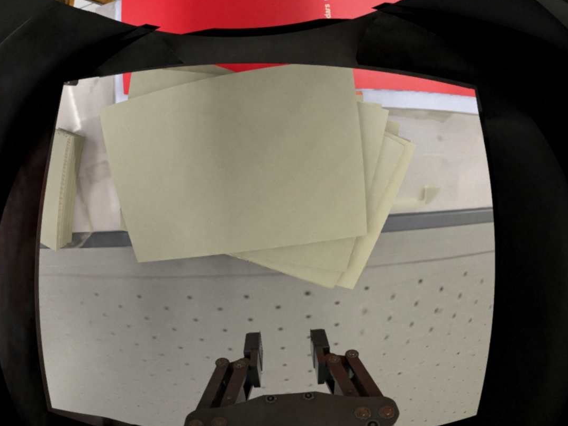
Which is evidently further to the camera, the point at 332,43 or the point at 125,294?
the point at 125,294

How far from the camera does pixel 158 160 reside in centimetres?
24.1

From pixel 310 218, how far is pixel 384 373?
35.1 centimetres

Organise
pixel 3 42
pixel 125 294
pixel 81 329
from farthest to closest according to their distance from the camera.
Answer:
pixel 81 329, pixel 125 294, pixel 3 42

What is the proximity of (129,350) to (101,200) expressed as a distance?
262 millimetres

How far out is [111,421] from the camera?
0.016 metres

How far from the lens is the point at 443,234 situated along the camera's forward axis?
34.9 cm

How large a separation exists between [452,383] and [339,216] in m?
0.495

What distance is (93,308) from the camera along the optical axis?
0.382 meters

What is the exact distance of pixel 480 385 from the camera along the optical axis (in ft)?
1.548

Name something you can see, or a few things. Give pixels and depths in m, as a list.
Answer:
- beige panel (204, 174): 0.247 m

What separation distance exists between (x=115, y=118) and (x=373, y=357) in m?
0.476

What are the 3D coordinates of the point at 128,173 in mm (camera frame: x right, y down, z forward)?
(-144, -37, 244)

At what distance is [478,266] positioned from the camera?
0.368m

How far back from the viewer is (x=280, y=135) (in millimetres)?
237

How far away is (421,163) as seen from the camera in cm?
32.2

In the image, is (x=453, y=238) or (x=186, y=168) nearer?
(x=186, y=168)

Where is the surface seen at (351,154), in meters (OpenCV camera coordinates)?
(0.058, -0.050, 0.243)
